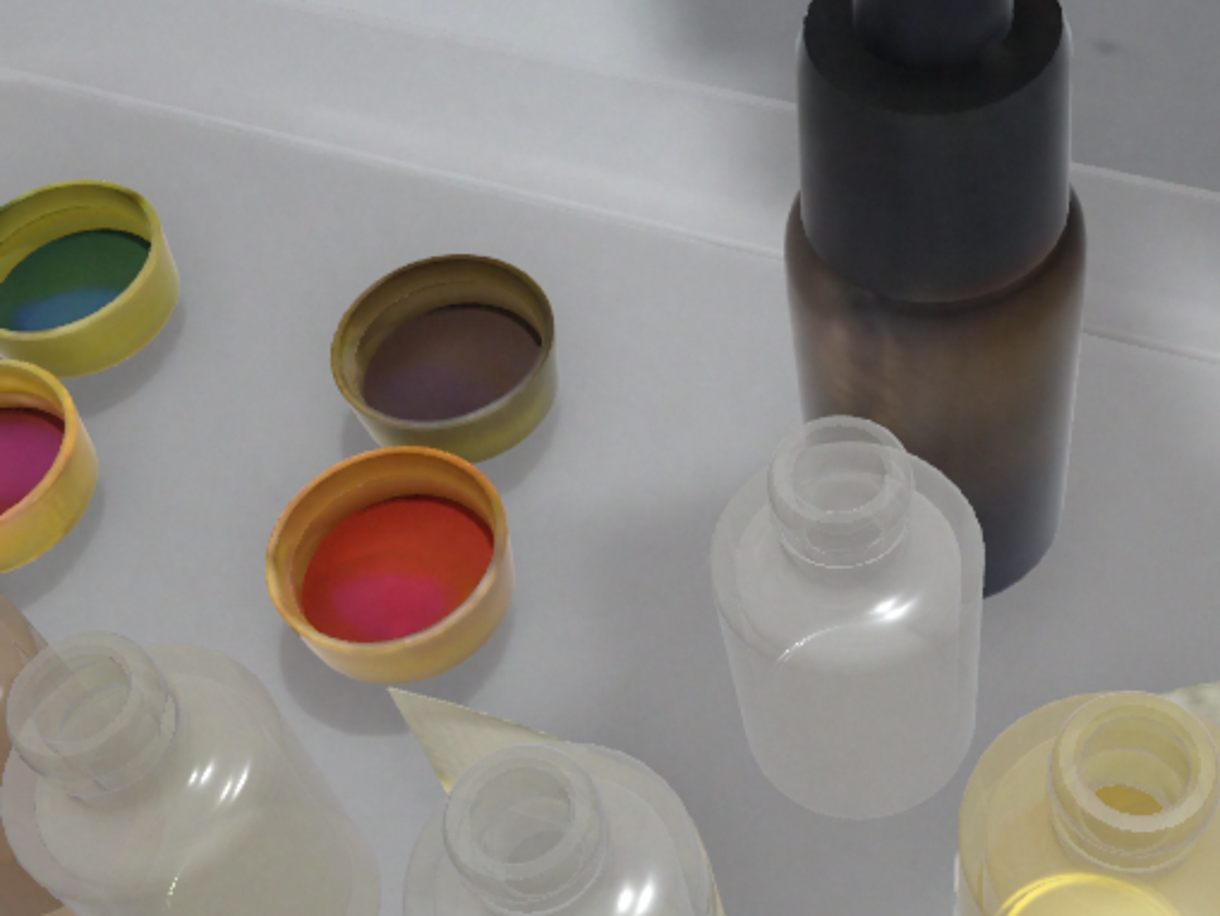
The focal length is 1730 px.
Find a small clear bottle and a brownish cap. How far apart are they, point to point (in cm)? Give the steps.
Small clear bottle: at (576, 862), depth ≈ 13.1 cm
Brownish cap: at (466, 380), depth ≈ 21.0 cm
Gap in the image plane ≈ 4.9 cm
Depth gap = 21.0 - 13.1 = 7.9 cm
Distance = √(gap in the image plane² + depth gap²) = √(4.9² + 7.9²) = 9.3 cm
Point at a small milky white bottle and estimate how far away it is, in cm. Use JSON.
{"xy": [121, 763], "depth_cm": 13.8}
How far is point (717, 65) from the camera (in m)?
0.246
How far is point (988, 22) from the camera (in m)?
0.134
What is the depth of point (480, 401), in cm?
20.8
